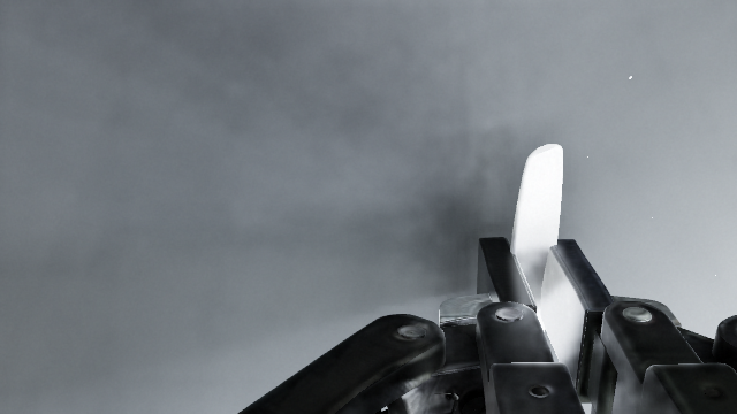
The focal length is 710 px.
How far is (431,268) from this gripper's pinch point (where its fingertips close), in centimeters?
2.3

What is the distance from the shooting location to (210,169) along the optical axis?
13.2 centimetres

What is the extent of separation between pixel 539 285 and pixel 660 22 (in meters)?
0.067

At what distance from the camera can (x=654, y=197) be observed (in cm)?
19.9

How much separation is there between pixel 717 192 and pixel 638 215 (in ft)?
0.100

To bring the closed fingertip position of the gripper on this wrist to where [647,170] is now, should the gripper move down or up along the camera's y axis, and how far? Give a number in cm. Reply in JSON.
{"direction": "up", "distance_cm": 2.7}

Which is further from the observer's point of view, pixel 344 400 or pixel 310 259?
pixel 310 259

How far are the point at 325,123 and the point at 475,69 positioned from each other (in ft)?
0.109

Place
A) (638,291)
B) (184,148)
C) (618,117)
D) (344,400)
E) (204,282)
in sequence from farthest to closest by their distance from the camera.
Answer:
(638,291), (618,117), (204,282), (184,148), (344,400)

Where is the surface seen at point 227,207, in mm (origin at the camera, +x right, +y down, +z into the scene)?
(-28, 0, 139)

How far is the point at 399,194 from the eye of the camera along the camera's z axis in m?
0.156

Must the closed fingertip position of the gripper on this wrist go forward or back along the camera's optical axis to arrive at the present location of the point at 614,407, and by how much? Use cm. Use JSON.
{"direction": "back", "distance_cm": 5.2}

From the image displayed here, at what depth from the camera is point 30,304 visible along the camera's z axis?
0.133m

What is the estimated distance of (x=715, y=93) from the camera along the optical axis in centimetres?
18.2

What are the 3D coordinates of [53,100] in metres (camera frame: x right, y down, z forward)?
(-0.050, -0.017, 0.112)

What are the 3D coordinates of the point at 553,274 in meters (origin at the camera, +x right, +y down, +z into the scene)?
(0.042, 0.015, 0.162)

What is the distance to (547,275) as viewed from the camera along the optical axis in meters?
0.168

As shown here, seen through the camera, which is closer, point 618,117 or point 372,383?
point 372,383

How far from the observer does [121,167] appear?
124mm

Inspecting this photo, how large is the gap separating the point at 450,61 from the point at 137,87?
60mm

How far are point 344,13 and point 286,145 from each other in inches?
1.09

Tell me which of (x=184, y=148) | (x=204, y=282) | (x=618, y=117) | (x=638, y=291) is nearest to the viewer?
(x=184, y=148)

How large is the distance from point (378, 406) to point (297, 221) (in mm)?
49

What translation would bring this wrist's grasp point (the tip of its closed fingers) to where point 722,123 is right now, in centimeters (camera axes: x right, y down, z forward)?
(5.8, -4.0, 1.8)

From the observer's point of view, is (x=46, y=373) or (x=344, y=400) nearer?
(x=344, y=400)

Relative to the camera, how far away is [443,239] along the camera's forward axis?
172 millimetres

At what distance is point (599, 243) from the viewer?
7.91 inches
